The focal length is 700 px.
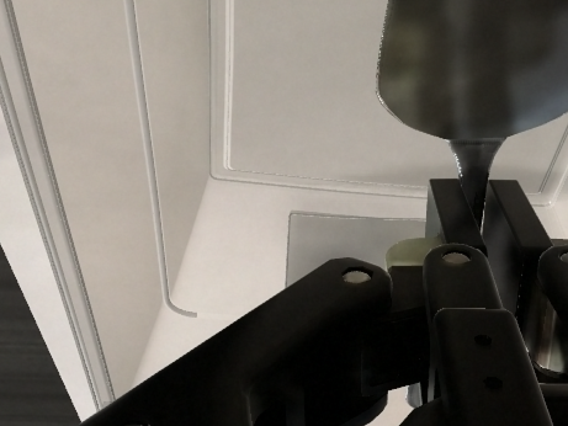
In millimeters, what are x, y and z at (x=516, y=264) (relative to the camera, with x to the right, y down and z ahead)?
(46, 10, 134)

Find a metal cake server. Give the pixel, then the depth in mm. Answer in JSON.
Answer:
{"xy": [499, 30], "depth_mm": 125}

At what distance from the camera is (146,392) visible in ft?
0.309

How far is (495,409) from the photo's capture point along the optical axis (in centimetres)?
8.2

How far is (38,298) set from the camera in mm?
398

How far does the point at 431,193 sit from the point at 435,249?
0.034 meters

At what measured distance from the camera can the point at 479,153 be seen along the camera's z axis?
0.153 meters

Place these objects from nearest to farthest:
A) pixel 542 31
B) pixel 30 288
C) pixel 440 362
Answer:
pixel 440 362 < pixel 542 31 < pixel 30 288

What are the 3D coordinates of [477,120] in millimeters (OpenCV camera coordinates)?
(42, -20, 147)

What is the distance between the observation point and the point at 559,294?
0.370 ft

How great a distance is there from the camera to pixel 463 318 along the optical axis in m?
0.099

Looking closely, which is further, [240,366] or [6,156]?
[6,156]

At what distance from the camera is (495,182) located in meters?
0.159

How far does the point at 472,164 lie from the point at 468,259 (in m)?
0.038

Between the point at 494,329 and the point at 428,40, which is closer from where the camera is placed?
the point at 494,329

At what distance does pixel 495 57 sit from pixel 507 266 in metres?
0.043

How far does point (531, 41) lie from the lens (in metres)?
0.127
